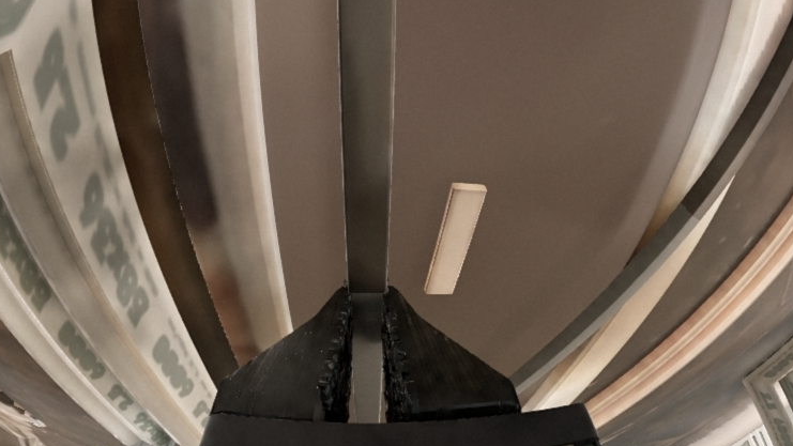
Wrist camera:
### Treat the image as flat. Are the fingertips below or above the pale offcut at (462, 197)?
below

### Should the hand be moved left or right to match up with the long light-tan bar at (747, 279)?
right

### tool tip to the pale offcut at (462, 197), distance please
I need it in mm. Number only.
82

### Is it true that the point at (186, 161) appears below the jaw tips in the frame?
no

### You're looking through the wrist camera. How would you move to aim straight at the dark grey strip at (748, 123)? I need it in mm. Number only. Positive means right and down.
[+213, -70]

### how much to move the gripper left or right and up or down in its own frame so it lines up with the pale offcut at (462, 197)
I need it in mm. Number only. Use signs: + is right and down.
[+48, -10]

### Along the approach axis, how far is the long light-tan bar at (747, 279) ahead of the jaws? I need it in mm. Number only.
86

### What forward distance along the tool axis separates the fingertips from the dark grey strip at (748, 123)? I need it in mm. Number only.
35

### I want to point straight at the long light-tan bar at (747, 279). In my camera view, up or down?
down

